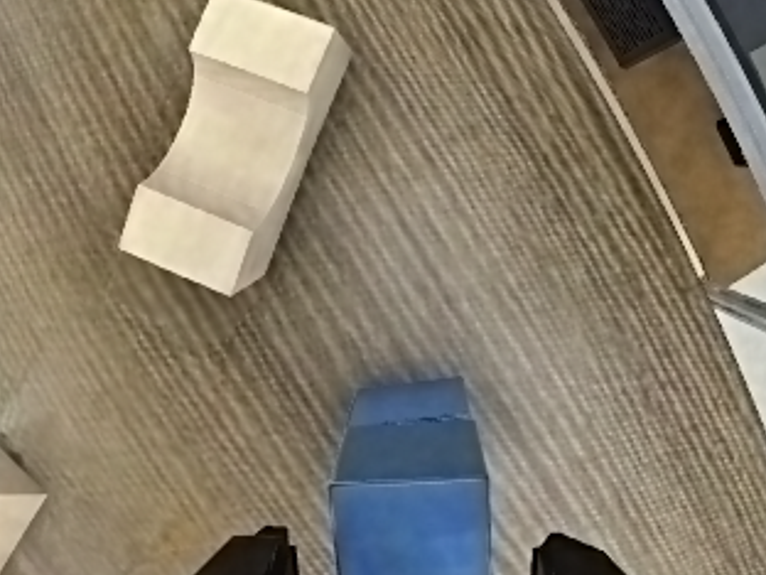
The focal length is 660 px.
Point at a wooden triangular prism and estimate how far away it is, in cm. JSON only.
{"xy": [6, 490], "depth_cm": 16.1}
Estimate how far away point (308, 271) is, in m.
0.165
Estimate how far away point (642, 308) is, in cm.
17.0
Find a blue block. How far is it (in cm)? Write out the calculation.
Pixel: (425, 470)
Edge pixels: (332, 520), (490, 512)
Size in the image = √((490 - 332)² + (520 - 512)²) = 158 px
True size ≈ 2.9 cm
Distance = focal length · true size / size in the image = 660 · 2.9 / 158 = 12.1 cm
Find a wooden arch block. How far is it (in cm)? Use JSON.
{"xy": [288, 87], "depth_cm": 12.8}
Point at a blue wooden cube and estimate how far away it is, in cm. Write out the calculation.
Pixel: (428, 409)
Edge pixels: (351, 406), (466, 397)
Size in the image = √((466 - 351)² + (406 - 397)²) = 115 px
True size ≈ 2.8 cm
Distance = focal length · true size / size in the image = 660 · 2.8 / 115 = 16.1 cm
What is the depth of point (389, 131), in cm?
15.9
